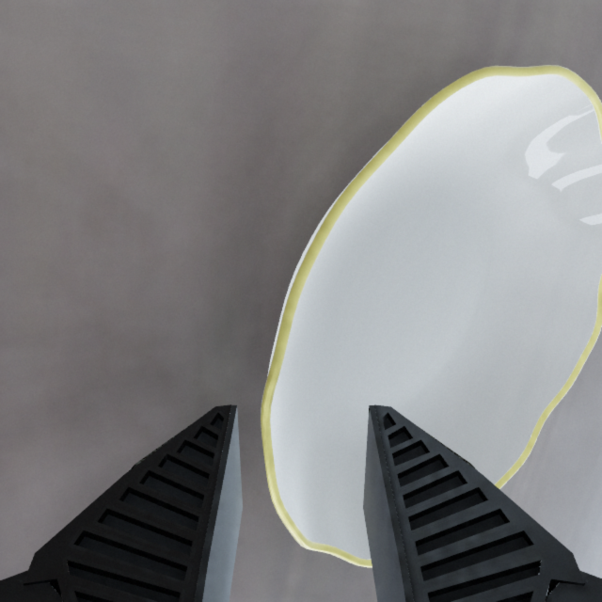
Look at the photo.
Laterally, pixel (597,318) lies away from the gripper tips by 112 millimetres to the right.
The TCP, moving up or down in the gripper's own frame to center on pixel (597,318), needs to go 19 millimetres down.
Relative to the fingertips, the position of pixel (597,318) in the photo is higher.
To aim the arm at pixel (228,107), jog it 17 millimetres to the left and 65 millimetres up.
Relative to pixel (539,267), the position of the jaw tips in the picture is lower.
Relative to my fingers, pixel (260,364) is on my left.
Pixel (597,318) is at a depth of 228 millimetres.
